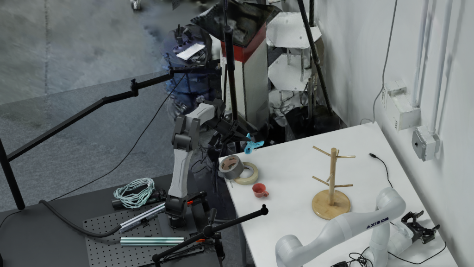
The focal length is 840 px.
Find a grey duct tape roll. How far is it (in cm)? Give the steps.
Pixel: (229, 162)
Edges: (219, 176), (241, 160)
Size in the image = sqrt((241 - 219)^2 + (176 - 160)^2) = 27 px
Real size: about 11.9 cm
Depth = focal length * real size / size in the image = 840 * 11.9 / 27 = 370.2 cm
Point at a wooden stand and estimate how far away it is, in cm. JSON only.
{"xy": [323, 205], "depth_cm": 355.5}
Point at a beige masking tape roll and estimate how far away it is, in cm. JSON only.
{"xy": [240, 181], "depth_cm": 366.7}
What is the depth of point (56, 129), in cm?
344.9
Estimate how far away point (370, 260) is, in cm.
329.7
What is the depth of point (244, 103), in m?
4.63
